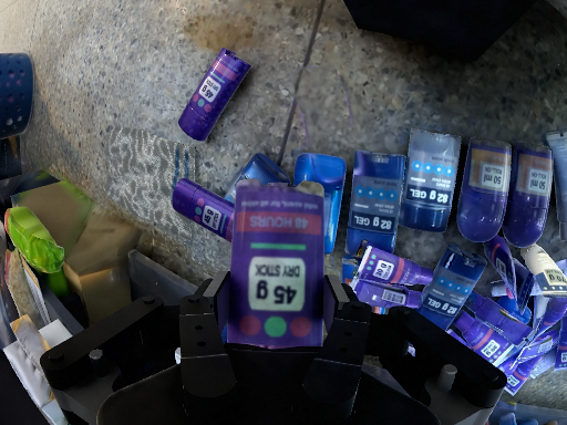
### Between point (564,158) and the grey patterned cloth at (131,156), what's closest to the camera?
Point (564,158), by the look of it.

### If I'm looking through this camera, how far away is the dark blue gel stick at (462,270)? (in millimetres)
I'd say 283mm.

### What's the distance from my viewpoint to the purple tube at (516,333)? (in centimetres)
Approximately 23.9cm.

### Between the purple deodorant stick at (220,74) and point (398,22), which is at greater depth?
The purple deodorant stick at (220,74), I'd say.

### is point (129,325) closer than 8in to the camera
Yes.

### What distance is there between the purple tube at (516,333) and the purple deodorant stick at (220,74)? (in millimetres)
Estimated: 495mm.

